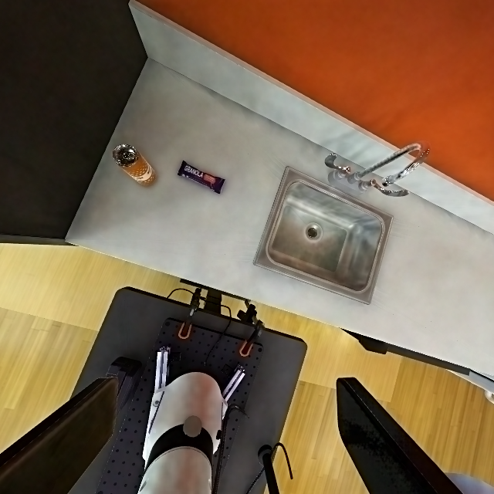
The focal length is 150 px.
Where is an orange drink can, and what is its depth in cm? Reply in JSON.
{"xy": [126, 152], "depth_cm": 36.2}
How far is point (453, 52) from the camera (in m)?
0.292
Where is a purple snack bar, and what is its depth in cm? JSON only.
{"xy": [191, 172], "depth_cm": 46.4}
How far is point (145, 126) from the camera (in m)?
0.463
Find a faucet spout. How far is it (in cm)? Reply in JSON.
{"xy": [424, 153], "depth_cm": 33.2}
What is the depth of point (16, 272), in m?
1.091
